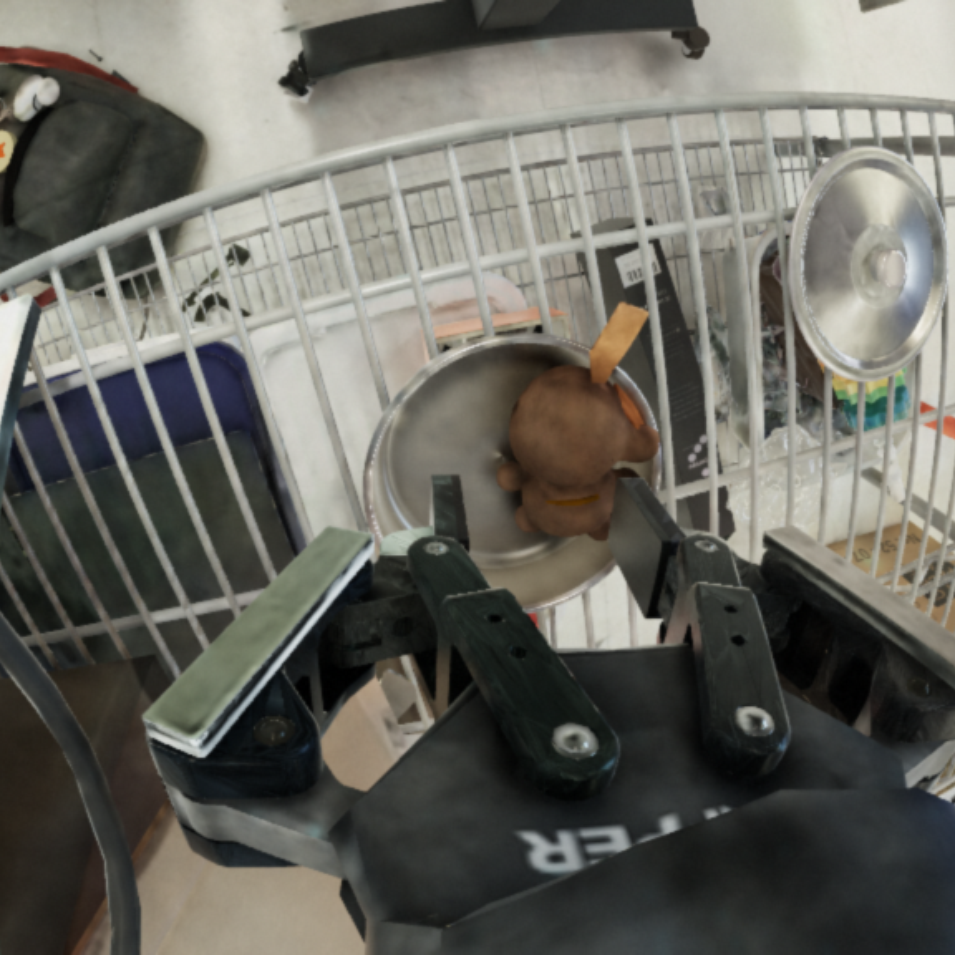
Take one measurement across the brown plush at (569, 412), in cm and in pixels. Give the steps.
Actual span ≈ 4.6 cm
Edges: (525, 387), (651, 458)
Span in the image = √((651 − 525)² + (458 − 387)²) = 145 px
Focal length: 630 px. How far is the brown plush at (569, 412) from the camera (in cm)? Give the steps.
Depth = focal length × actual span / span in the image = 630 × 4.6 / 145 = 20.0 cm
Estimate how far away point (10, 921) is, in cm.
13.1
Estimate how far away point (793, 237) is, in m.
0.19
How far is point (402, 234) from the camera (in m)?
0.19
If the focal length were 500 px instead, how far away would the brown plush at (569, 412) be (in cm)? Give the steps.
Depth = focal length × actual span / span in the image = 500 × 4.6 / 145 = 15.9 cm
